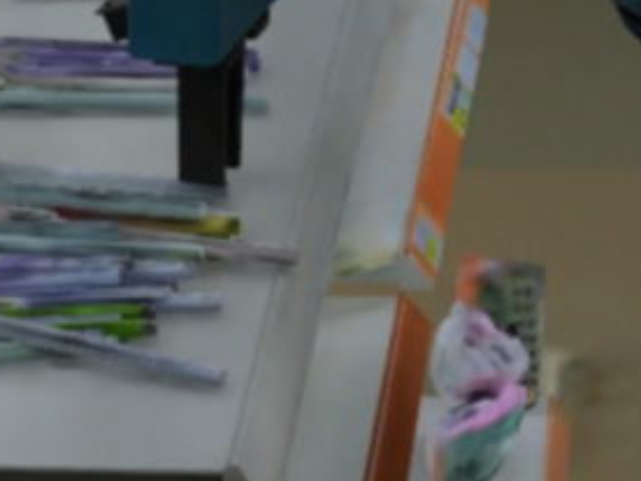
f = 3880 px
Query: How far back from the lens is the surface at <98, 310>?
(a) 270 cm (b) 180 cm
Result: (b) 180 cm
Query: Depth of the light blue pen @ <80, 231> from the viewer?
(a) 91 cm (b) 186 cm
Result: (b) 186 cm
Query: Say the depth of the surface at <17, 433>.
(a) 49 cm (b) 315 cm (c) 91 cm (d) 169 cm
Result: (d) 169 cm
